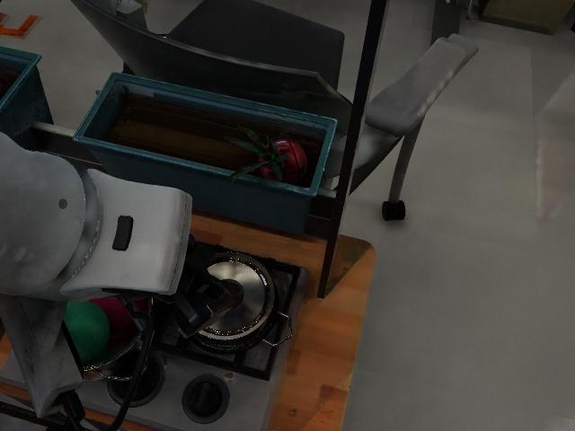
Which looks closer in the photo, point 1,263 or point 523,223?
point 1,263

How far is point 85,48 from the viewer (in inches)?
66.57

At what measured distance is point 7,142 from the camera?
0.884ft

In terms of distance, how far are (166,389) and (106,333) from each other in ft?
0.320

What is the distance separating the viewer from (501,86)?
5.397 ft

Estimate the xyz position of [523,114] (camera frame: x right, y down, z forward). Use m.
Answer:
(0.717, -0.307, 1.584)

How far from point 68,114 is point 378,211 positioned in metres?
0.946

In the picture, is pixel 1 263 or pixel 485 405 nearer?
pixel 1 263

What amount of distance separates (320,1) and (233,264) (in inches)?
59.96

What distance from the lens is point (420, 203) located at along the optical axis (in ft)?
4.595

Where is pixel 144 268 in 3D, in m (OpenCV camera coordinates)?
(-0.083, 0.030, 0.301)

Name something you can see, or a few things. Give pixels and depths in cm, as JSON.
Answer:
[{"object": "red toy", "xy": [289, 167], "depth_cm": 53.2}, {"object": "stove knob", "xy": [201, 398], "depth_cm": 53.2}]

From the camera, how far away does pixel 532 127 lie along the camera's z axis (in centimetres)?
155.5

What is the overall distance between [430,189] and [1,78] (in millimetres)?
1090

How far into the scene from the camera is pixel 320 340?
0.604m

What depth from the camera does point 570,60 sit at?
5.637 feet

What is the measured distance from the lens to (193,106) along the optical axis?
589mm

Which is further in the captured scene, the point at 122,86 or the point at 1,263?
the point at 122,86
